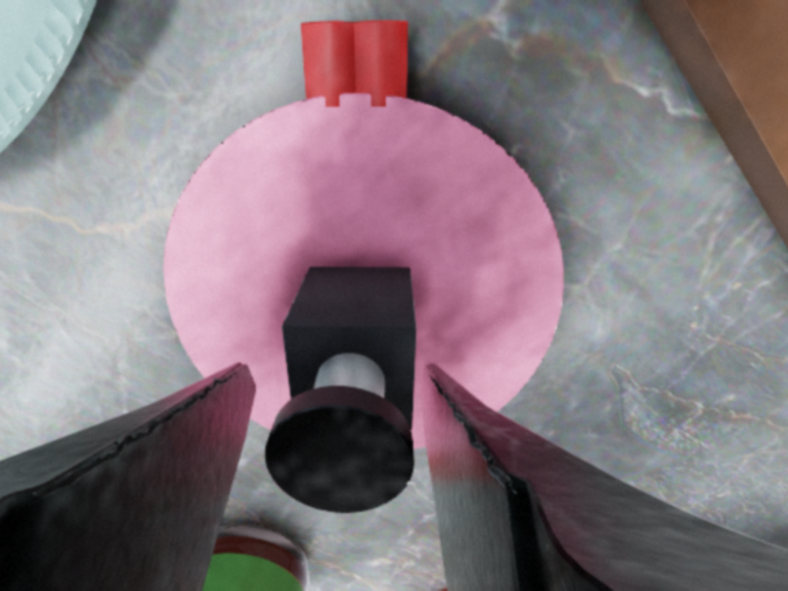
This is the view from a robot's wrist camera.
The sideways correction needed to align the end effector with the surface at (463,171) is 0.031 metres to the right.
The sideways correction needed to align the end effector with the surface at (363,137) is 0.008 metres to the right.
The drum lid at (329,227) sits 0.102 metres from the camera.
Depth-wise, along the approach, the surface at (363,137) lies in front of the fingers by 0.027 metres.
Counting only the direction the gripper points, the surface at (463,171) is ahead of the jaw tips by 0.024 metres.
